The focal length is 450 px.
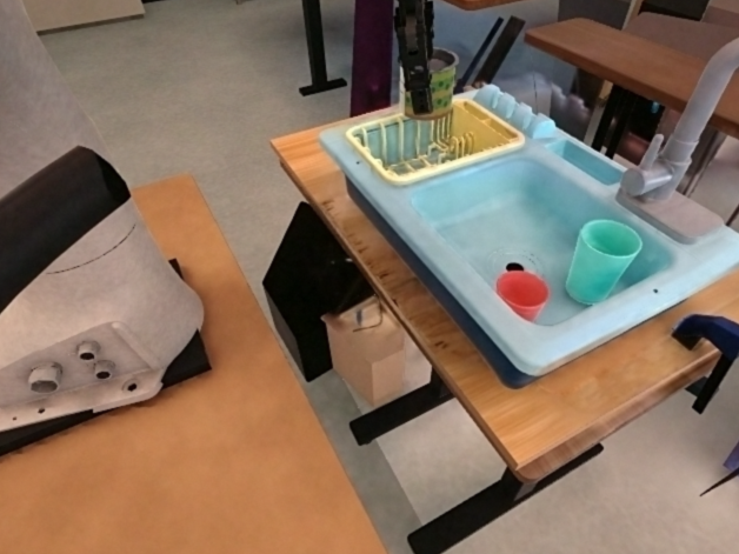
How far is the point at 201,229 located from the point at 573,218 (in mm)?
467

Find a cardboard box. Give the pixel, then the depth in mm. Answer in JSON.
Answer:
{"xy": [351, 325], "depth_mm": 1082}

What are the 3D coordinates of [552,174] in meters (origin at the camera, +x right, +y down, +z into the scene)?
(0.203, -0.114, 0.500)

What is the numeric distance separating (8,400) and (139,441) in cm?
12.4

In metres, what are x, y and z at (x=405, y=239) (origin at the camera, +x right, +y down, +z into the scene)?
(0.034, -0.036, 0.430)

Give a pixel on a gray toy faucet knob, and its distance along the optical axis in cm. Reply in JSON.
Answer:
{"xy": [644, 179], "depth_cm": 39.6}

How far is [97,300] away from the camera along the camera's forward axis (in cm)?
38.0

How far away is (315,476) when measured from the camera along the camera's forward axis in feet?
1.26

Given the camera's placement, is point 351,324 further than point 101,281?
Yes

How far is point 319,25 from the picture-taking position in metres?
2.21

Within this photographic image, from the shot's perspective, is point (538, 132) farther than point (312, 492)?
Yes

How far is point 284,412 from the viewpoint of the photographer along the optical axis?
0.43 m

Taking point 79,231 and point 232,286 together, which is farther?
point 232,286

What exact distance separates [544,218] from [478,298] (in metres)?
0.20

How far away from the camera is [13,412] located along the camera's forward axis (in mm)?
415

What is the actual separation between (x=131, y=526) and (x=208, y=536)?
65 millimetres

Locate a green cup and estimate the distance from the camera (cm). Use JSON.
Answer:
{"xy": [596, 253], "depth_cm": 38.2}

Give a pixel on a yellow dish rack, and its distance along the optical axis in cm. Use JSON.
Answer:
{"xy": [480, 133], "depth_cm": 56.3}

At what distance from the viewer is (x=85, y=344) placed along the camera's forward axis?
0.39m

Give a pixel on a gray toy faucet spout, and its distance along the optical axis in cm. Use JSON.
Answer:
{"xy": [718, 71], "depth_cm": 35.1}

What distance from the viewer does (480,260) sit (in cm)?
47.7

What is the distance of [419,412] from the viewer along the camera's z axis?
3.548 feet
